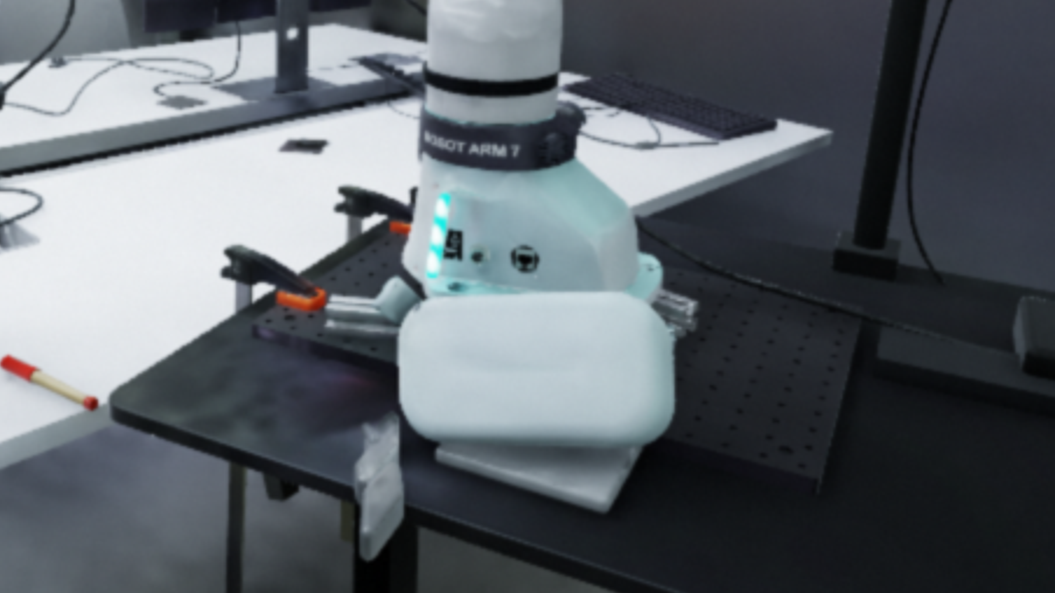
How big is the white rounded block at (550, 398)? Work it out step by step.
Real size ≈ 18.2 cm
Edge pixels: (399, 389), (673, 406)
Size in pixels = sqrt((673 - 399)^2 + (406 - 389)^2) = 275 px
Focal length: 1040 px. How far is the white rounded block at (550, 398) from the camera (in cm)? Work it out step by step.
Distance from the camera = focal length * real size / size in pixels = 1040 * 18.2 / 275 = 68.8 cm
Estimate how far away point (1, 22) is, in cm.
267.6
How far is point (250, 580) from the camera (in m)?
1.839
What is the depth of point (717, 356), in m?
0.844
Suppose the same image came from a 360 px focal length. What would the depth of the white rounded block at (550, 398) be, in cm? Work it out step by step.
Distance from the camera = focal length * real size / size in pixels = 360 * 18.2 / 275 = 23.8 cm
